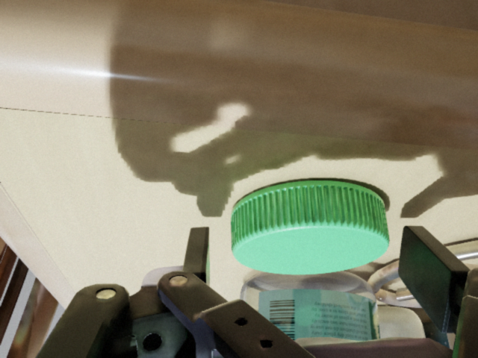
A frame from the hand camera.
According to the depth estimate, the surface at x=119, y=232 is 0.19 meters from the camera.
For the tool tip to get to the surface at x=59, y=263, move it 0.12 meters left, 0.04 meters down and 0.06 meters forward.
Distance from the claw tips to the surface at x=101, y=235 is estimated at 0.09 meters.
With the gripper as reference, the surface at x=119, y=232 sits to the left.
